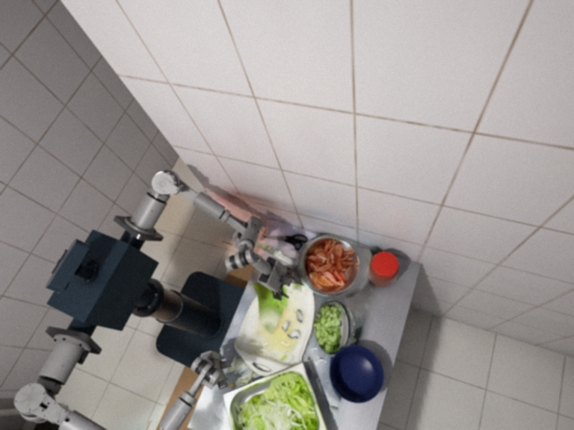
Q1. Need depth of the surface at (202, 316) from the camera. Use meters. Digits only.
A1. 1.99

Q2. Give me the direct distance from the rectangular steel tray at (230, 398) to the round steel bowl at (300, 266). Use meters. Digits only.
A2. 0.57

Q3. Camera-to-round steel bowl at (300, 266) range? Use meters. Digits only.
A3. 1.62

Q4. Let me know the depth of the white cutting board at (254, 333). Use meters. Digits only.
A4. 1.57

